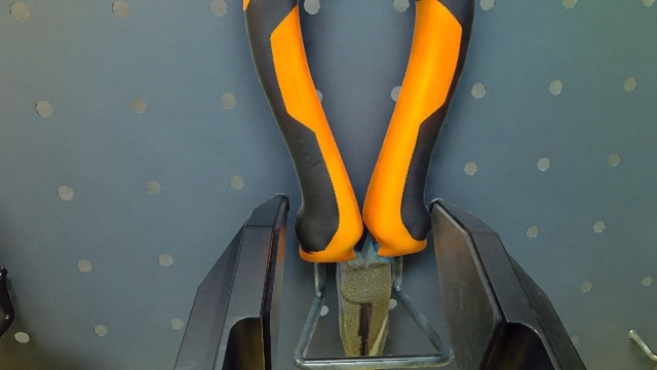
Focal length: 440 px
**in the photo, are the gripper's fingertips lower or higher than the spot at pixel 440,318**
In the photo, the gripper's fingertips appear higher than the spot at pixel 440,318.

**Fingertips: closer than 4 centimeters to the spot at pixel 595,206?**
Nope

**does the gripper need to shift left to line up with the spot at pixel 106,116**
Yep

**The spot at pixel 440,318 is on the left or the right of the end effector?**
The spot at pixel 440,318? right.

